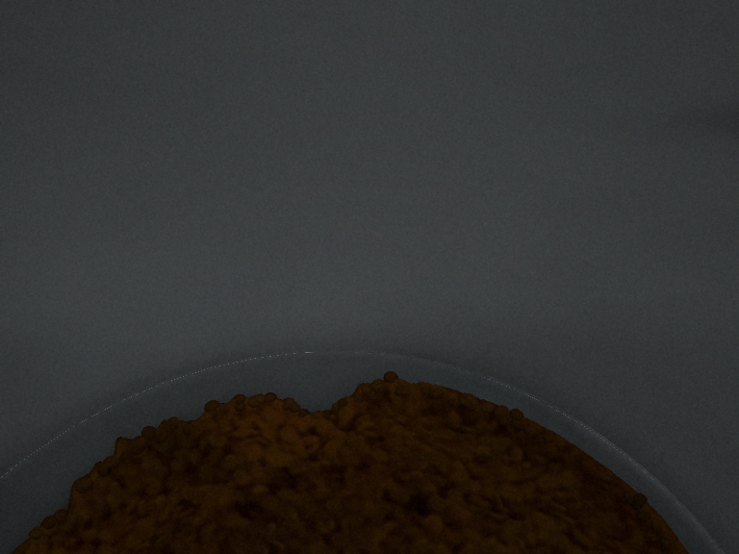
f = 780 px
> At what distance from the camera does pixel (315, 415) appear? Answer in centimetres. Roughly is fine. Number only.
20
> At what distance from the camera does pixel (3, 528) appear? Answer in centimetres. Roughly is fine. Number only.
18
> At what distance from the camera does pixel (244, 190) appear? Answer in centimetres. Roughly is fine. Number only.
30
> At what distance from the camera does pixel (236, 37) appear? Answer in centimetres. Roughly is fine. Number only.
40
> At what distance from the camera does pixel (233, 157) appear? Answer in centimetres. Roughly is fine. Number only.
32
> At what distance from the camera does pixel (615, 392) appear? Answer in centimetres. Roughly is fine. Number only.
23
